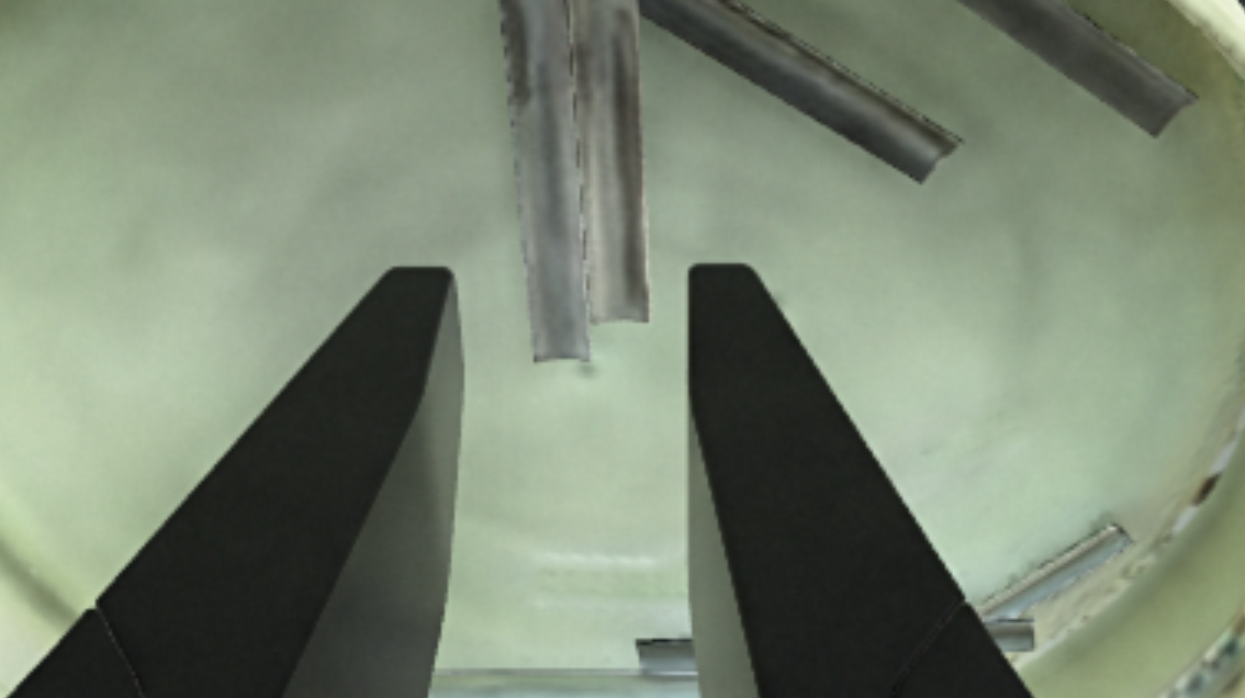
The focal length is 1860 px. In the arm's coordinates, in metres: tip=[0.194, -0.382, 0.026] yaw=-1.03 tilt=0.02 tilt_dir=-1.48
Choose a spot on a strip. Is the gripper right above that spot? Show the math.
Strip: at (551, 689)
Where the gripper would land: (578, 241)
Error right in the image ≈ -0.004 m
Error up in the image ≈ -0.050 m
Image right, in the arm's axes = (cos(yaw), sin(yaw)) = (cos(-1.03), sin(-1.03)) = (0.515, -0.857)
Image up, in the arm's axes = (-sin(yaw), cos(yaw)) = (0.857, 0.515)
Move = error right × image right + error up × image up = -0.004 × (0.515, -0.857) + (-0.050) × (0.857, 0.515) = (-0.045, -0.022) m
Goal = tip + move = (0.194, -0.382) + (-0.045, -0.022) = (0.149, -0.404) m
Length of the move = √((-0.045)² + (-0.022)²) = 0.050 m
Lined up (within 0.02 m)? 0.050 ≥ 0.02, so no
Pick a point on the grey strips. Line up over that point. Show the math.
Grey strips: at (1035, 590)
Where the gripper would land: (578, 241)
Error right in the image ≈ 0.036 m
Error up in the image ≈ -0.038 m
Image right, in the arm's axes = (cos(yaw), sin(yaw)) = (cos(-1.03), sin(-1.03)) = (0.515, -0.857)
Image up, in the arm's axes = (-sin(yaw), cos(yaw)) = (0.857, 0.515)
Move = error right × image right + error up × image up = 0.036 × (0.515, -0.857) + (-0.038) × (0.857, 0.515) = (-0.014, -0.050) m
Goal = tip + move = (0.194, -0.382) + (-0.014, -0.050) = (0.180, -0.432) m
Length of the move = √((-0.014)² + (-0.050)²) = 0.052 m
Already lined up (within 0.02 m)? 0.052 ≥ 0.02, so no
